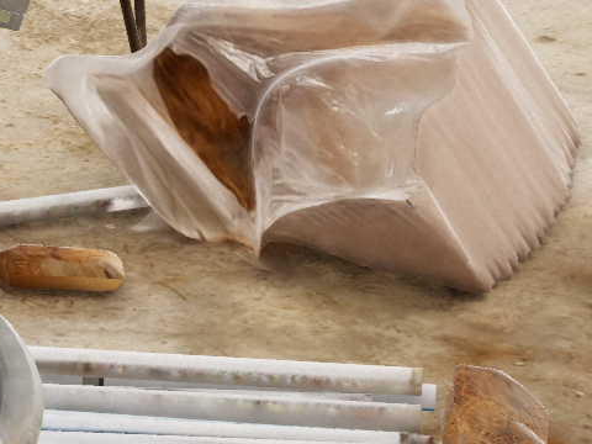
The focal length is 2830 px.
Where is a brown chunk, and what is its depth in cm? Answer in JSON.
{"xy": [28, 260], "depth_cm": 184.8}
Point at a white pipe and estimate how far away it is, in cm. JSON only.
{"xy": [20, 211], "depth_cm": 194.5}
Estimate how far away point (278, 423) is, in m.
1.65
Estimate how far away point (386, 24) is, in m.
1.96
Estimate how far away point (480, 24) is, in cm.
199.2
